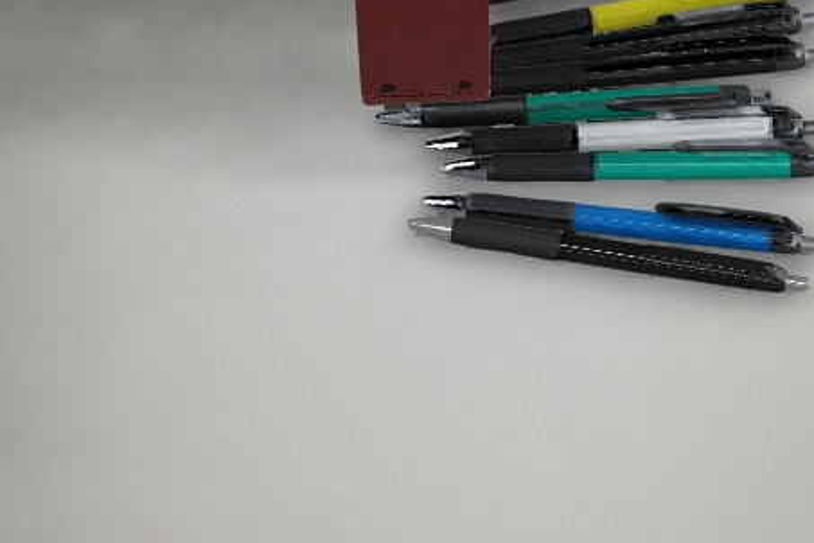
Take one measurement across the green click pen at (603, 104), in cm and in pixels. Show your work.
Actual span: about 14.4 cm
Edge pixels: (375, 117), (772, 96)
Apparent span = sqrt((772 - 375)^2 + (117 - 96)^2) = 398 px
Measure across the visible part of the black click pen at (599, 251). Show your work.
Actual span: about 12.8 cm
Edge pixels: (451, 230), (808, 282)
Apparent span = sqrt((808 - 451)^2 + (282 - 230)^2) = 361 px
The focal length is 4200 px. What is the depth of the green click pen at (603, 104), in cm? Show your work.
Distance from the camera = focal length * actual span / apparent span = 4200 * 14.4 / 398 = 152.0 cm
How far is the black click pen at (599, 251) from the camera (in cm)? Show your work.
Distance from the camera = focal length * actual span / apparent span = 4200 * 12.8 / 361 = 148.9 cm
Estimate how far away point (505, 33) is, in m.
1.541
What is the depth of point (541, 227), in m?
1.498
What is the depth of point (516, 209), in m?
1.496
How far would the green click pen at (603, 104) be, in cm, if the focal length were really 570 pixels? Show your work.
Distance from the camera = focal length * actual span / apparent span = 570 * 14.4 / 398 = 20.6 cm
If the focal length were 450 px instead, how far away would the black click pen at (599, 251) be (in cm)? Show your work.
Distance from the camera = focal length * actual span / apparent span = 450 * 12.8 / 361 = 16.0 cm
